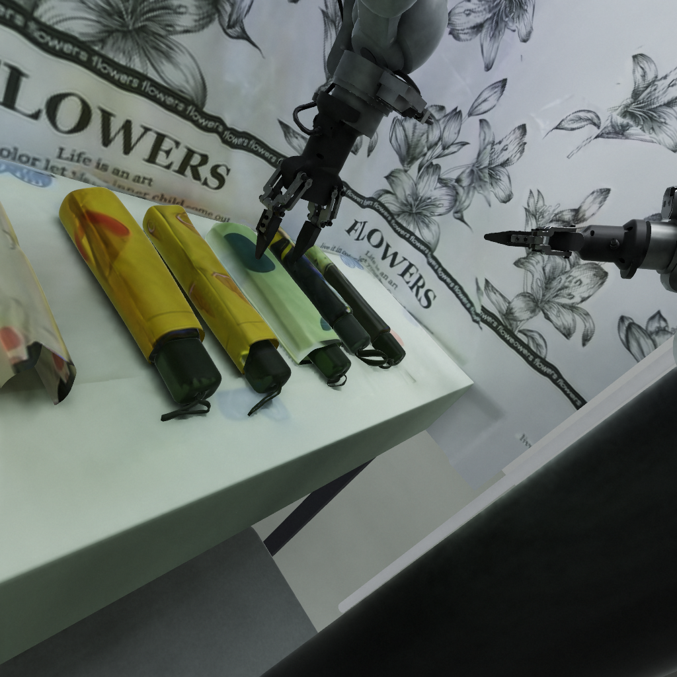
The vector from the black umbrella at (332, 362) to pixel (367, 431) has a length of 93mm.
The distance from the yellow sleeve at (163, 304) to pixel (176, 489) is 155mm.
From the viewpoint of this photo, the yellow sleeve at (163, 304) is 360mm away.
